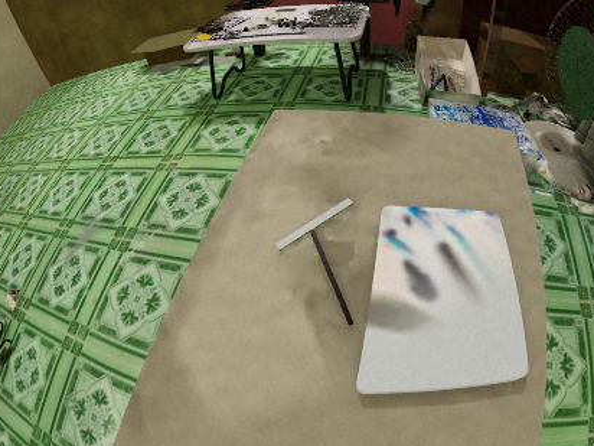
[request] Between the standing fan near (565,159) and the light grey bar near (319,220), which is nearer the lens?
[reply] The light grey bar is nearer the lens.
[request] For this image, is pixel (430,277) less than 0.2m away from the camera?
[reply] No
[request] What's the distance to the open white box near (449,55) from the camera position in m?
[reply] That's 1.038m.
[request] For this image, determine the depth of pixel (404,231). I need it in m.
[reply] I'd estimate 0.421m.
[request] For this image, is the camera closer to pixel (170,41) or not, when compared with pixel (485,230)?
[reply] No
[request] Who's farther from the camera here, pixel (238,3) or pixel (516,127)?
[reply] pixel (238,3)
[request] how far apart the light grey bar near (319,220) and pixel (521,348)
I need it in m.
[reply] Best guess: 0.328m.
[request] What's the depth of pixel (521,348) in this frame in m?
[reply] Roughly 0.298m from the viewpoint.
